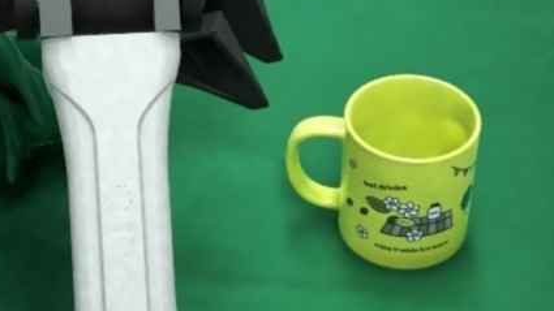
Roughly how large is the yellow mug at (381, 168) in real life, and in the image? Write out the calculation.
Physical size ≈ 12.2 cm
Opposite edges: (285, 155), (473, 181)
Apparent size = sqrt((473 - 285)^2 + (181 - 155)^2) = 190 px
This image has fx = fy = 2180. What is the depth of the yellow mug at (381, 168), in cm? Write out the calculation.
Distance = focal length * physical size / apparent size = 2180 * 12.2 / 190 = 140.0 cm
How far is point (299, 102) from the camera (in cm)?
153.1
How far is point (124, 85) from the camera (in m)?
1.02
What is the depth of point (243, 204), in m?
1.45
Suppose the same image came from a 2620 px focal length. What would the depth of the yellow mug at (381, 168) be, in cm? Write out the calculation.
Distance = focal length * physical size / apparent size = 2620 * 12.2 / 190 = 168.2 cm
